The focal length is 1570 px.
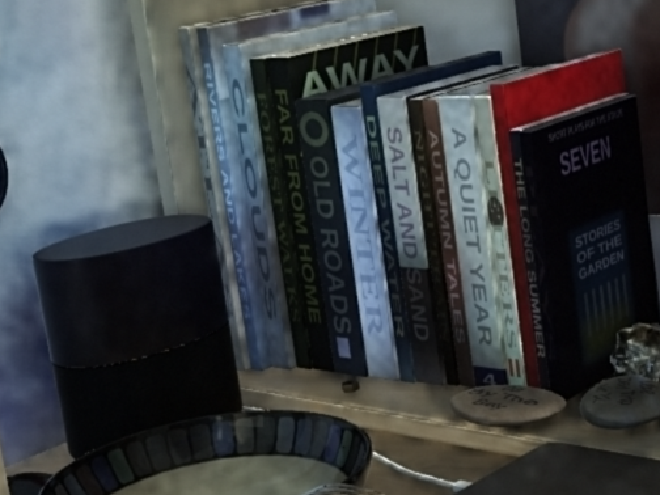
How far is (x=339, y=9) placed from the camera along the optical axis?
1.316 m

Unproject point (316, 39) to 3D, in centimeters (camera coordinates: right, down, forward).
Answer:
(-1.1, -16.7, 126.8)

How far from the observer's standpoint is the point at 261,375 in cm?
127.0

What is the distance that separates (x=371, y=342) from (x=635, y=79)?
28.4 centimetres

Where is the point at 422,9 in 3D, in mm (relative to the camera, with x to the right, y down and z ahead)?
(80, -206, 1358)

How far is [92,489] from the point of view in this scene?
99.3 cm

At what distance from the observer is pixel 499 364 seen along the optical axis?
1.133m

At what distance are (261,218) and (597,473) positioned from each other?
39.7 centimetres

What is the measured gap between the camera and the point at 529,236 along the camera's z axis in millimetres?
1085

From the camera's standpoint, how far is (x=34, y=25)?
1289 millimetres

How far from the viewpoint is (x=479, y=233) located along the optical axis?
1114 mm

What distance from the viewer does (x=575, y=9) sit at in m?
1.198

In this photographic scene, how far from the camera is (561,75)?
1.116 m

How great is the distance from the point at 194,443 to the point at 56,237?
340mm

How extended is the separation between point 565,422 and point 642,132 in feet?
0.826

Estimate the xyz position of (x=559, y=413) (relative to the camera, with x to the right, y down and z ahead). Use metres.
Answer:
(0.159, 0.115, 1.080)
